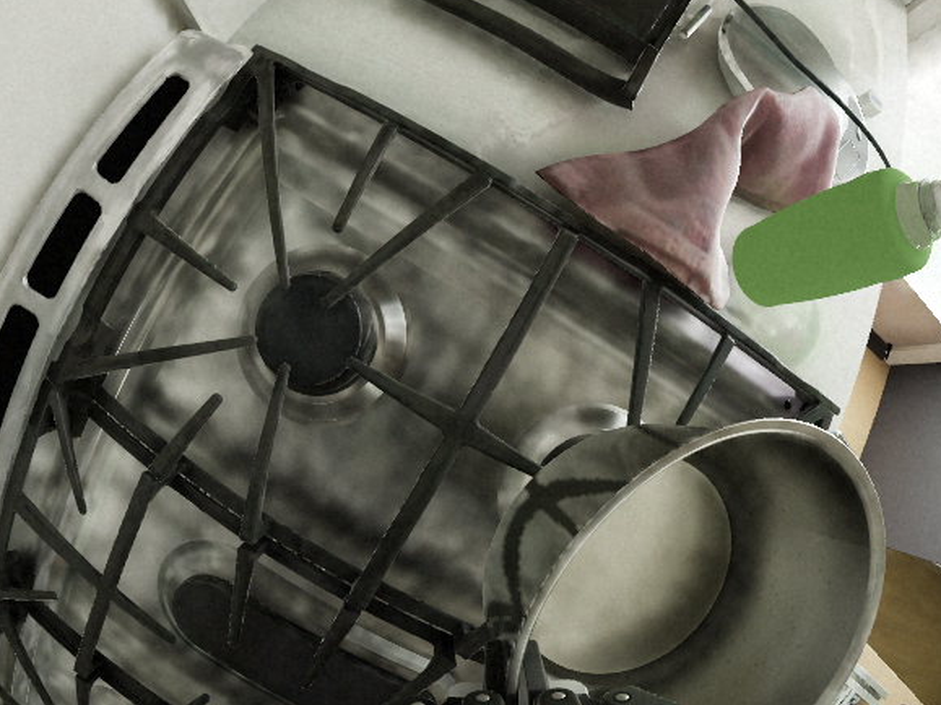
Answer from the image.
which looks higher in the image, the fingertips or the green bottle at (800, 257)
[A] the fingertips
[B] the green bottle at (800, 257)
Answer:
B
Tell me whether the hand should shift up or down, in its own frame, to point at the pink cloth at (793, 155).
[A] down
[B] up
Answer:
B
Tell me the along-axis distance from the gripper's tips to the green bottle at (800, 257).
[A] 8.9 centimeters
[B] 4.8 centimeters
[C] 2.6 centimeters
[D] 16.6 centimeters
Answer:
A
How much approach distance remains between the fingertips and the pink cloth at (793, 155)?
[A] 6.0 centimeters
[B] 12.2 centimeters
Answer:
B
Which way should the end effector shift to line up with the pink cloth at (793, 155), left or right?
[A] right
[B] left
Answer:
A
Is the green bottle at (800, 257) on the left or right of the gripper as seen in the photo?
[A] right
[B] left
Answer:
A
